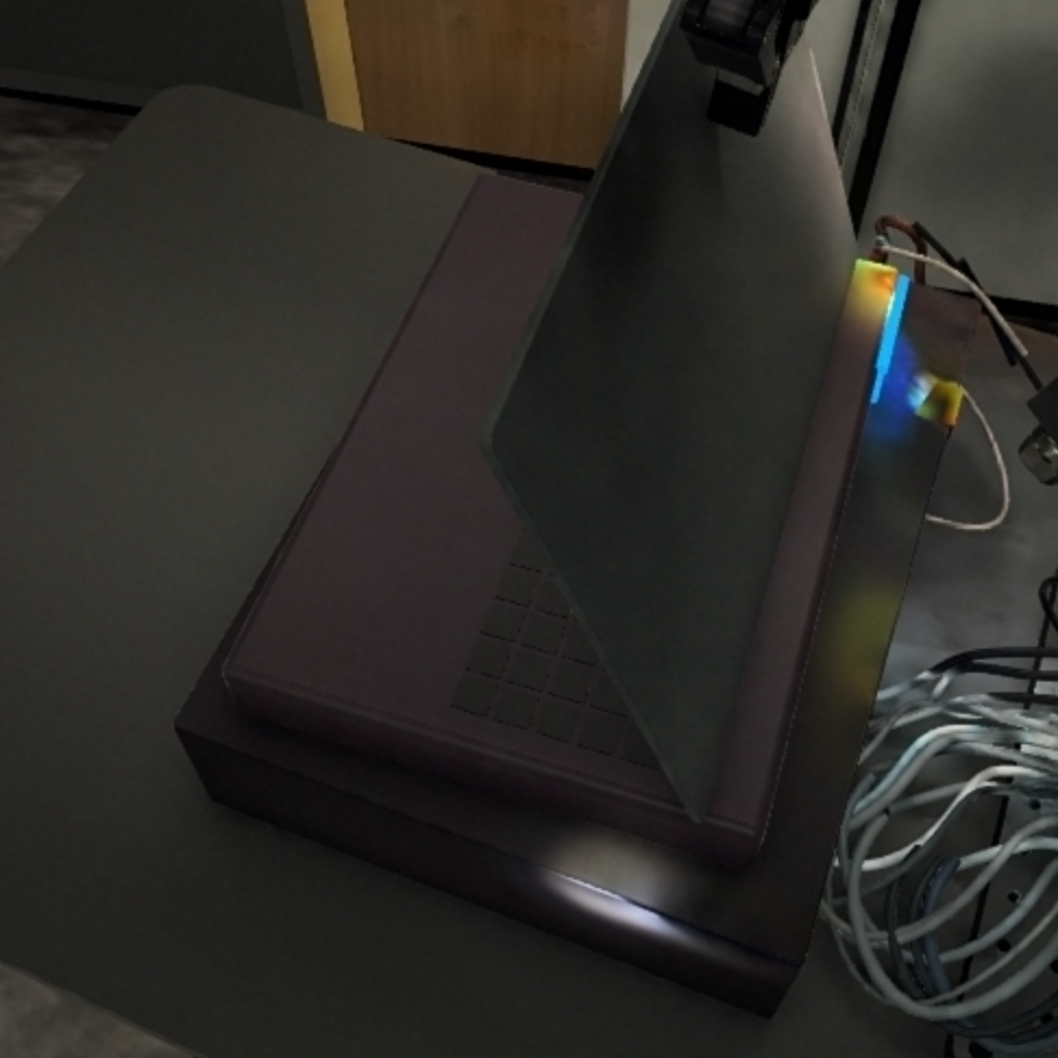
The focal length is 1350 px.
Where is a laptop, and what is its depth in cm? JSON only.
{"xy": [536, 484], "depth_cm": 40.8}
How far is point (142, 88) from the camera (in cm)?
227.6
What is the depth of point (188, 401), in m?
0.844
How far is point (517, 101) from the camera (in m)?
2.144
